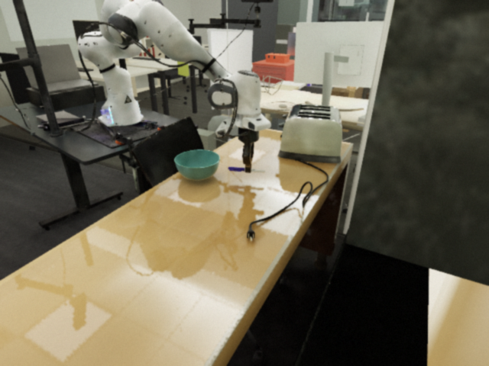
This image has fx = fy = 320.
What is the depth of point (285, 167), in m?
1.319
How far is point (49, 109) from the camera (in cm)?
144.0
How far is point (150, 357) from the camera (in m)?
0.588
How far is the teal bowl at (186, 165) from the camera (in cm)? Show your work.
Physical size ~ 15.4 cm
Edges: (175, 164), (218, 164)
Size in pixels = 218 - 175 = 43 px
Distance = focal length * physical size / size in pixels = 320 * 15.4 / 43 = 114.6 cm
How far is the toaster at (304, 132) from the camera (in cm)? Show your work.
Physical size ~ 24.2 cm
Edges: (282, 131), (342, 134)
Size in pixels = sqrt((342 - 282)**2 + (134 - 131)**2) = 60 px
Distance = focal length * physical size / size in pixels = 320 * 24.2 / 60 = 129.1 cm
